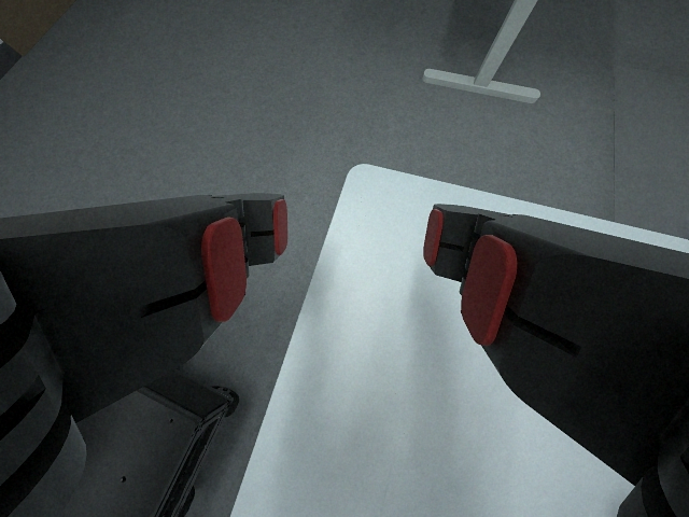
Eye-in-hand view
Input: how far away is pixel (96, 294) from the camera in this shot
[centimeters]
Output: approx. 4.7 centimeters
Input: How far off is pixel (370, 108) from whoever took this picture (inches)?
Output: approx. 52.1 inches
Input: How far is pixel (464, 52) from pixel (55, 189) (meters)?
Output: approx. 2.511 meters
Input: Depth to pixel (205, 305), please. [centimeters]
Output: approx. 6.8 centimeters
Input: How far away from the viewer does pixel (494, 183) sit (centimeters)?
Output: approx. 116.9 centimeters
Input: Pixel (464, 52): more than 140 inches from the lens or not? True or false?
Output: false
